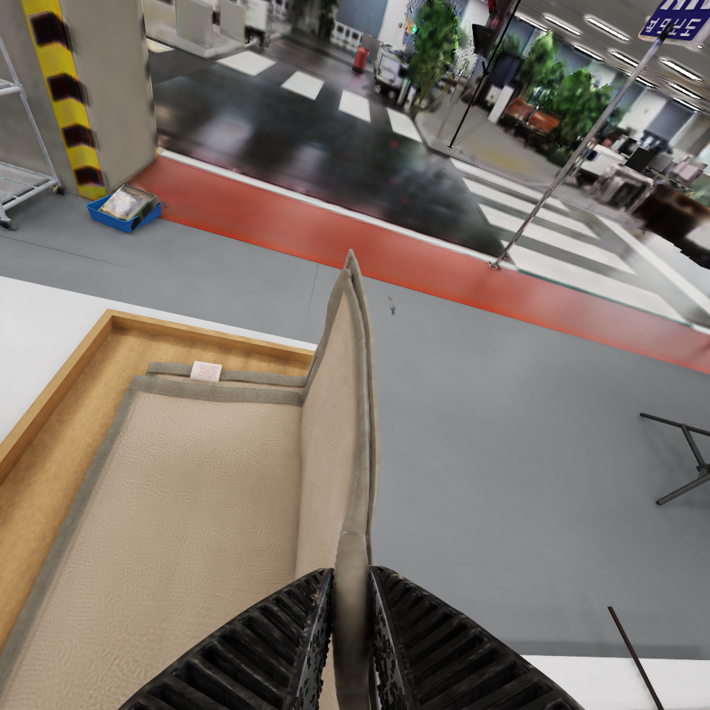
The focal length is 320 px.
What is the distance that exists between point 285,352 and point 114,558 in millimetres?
232

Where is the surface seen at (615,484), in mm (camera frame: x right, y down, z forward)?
(1250, 621, 1538)

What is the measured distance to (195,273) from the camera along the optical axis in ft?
5.293

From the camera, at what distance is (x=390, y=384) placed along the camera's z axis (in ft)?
4.989

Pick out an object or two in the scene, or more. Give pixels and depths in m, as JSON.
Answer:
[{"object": "black rod", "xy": [622, 631], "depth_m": 0.971}, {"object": "wooden tray wall", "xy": [75, 361], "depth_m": 0.294}]

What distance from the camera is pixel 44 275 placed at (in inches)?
52.34

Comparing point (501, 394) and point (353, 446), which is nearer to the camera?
point (353, 446)

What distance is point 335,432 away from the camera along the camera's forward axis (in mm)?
194

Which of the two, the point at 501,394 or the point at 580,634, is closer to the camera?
the point at 580,634

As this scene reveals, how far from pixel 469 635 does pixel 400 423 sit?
1355 mm

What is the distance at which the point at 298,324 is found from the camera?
1.597 m

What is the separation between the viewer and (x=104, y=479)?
0.250 m

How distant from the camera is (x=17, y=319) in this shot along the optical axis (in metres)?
0.328

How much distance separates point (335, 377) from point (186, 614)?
185mm

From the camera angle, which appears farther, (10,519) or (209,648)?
(10,519)

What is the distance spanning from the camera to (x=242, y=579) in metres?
0.229

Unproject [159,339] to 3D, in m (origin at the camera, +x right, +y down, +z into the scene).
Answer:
(-0.218, -0.017, 0.356)

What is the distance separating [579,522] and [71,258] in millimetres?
2473
